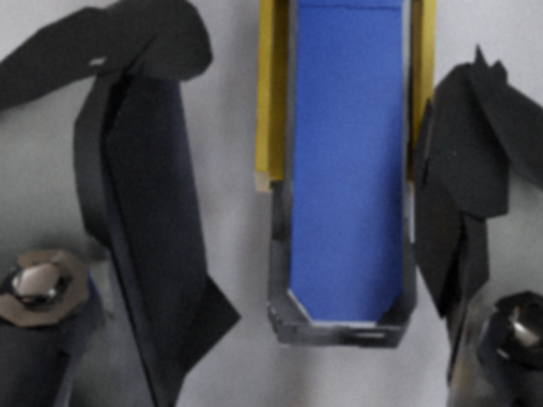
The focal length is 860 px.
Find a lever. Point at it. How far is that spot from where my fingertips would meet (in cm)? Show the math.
Where the fingertips would meet: pixel (314, 102), depth ≈ 13.2 cm
Lever: pixel (345, 15), depth ≈ 14.8 cm
Ahead = object depth − fingertip depth = 14.8 − 13.2 = 1.6 cm
Right of the fingertips ≈ 0.6 cm
Down from the fingertips ≈ -1.7 cm
Straight-line distance = √(ahead² + right² + down²) = √(1.6² + 0.6² + (-1.7)²) = 2.4 cm
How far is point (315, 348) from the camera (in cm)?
21.2
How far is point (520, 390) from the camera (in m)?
0.081
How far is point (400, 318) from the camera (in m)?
0.149
